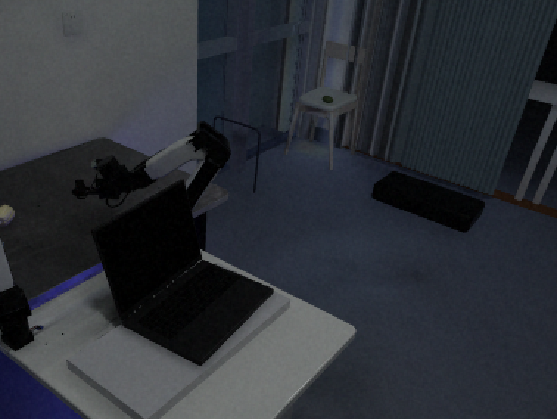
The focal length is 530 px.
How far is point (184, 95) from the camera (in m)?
2.79
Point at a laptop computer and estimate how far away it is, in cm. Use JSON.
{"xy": [208, 317], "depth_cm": 139.1}
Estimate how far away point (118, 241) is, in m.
1.32
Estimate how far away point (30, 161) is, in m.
2.20
